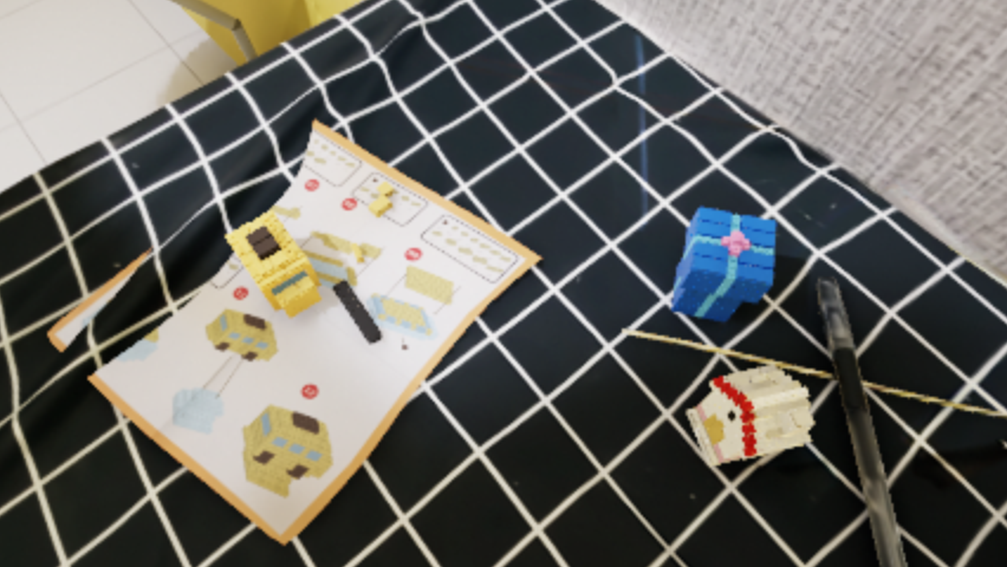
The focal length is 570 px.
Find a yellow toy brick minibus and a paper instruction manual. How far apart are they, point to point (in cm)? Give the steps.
Yellow toy brick minibus: pixel (299, 294), depth ≈ 28.4 cm
Paper instruction manual: pixel (244, 372), depth ≈ 28.5 cm
Difference in the image plane ≈ 4.8 cm
Depth difference = 28.5 − 28.4 = 0.1 cm
Straight-line distance = √(difference in the image plane² + depth difference²) = √(4.8² + 0.1²) = 4.8 cm
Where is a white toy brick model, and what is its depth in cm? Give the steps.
Location: (741, 409)
Edge pixels: (693, 428), (808, 399)
Apparent size = √((808 − 693)² + (428 − 399)²) = 119 px
Actual size ≈ 5.1 cm
Depth = focal length × actual size / apparent size = 570 × 5.1 / 119 = 24.4 cm
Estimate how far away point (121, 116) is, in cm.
137.9
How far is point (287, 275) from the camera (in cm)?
27.9
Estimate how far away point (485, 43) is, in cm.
38.2
